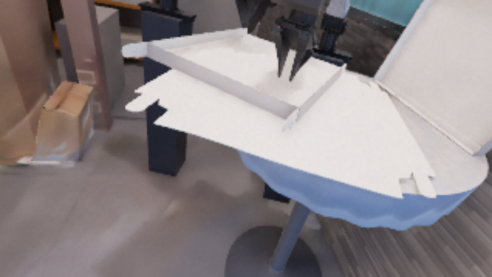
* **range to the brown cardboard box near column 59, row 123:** 108.0 cm.
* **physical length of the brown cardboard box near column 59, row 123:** 38.8 cm.
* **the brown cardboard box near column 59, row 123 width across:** 25.8 cm.
